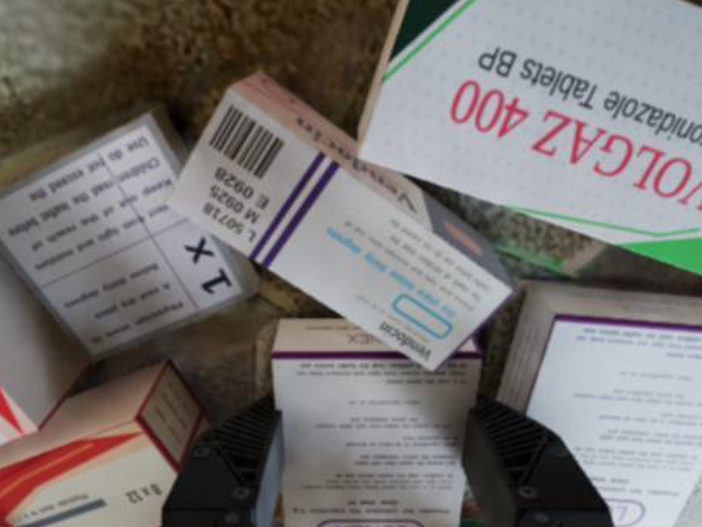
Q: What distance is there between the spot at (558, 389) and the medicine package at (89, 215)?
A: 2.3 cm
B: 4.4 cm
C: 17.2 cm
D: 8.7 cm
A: C
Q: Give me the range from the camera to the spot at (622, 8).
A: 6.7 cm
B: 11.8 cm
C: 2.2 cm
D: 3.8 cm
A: B
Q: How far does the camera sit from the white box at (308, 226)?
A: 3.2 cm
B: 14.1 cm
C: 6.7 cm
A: B
